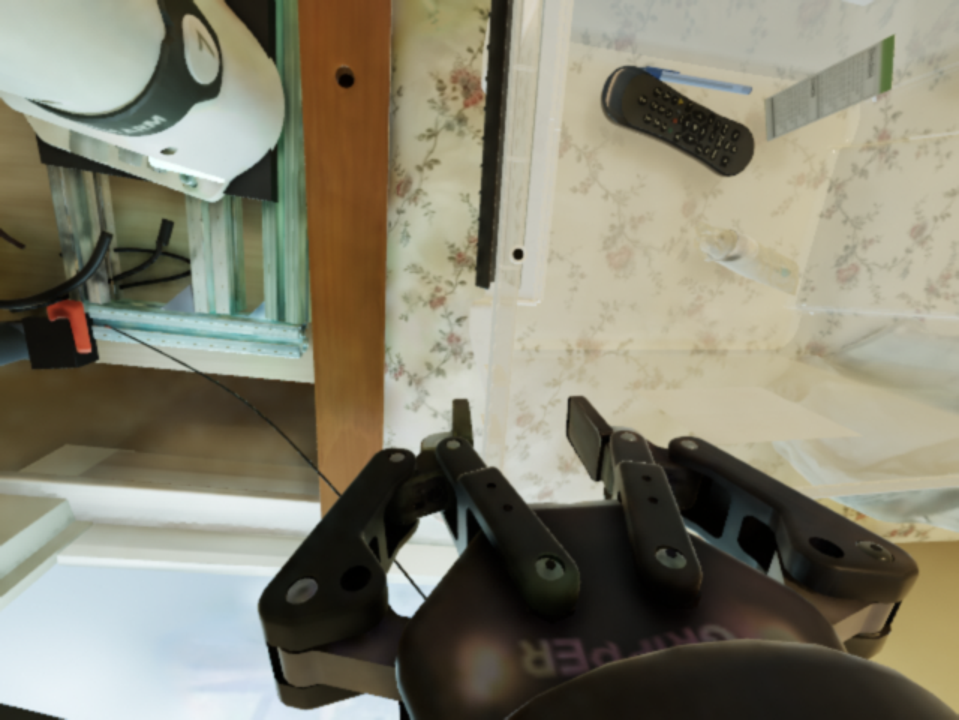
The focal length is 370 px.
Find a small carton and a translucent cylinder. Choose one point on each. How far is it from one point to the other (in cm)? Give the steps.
Small carton: pixel (811, 102), depth ≈ 39.4 cm
Translucent cylinder: pixel (709, 245), depth ≈ 43.2 cm
Offset across the image ≈ 16.3 cm
Depth offset = 43.2 - 39.4 = 3.8 cm
Total distance = √(offset across the image² + depth offset²) = √(16.3² + 3.8²) = 16.7 cm
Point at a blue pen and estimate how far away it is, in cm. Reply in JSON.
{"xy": [681, 78], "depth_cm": 39.8}
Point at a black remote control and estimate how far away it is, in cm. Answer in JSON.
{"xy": [673, 116], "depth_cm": 39.0}
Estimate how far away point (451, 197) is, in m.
0.421
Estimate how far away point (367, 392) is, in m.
0.363
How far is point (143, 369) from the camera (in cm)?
117.0
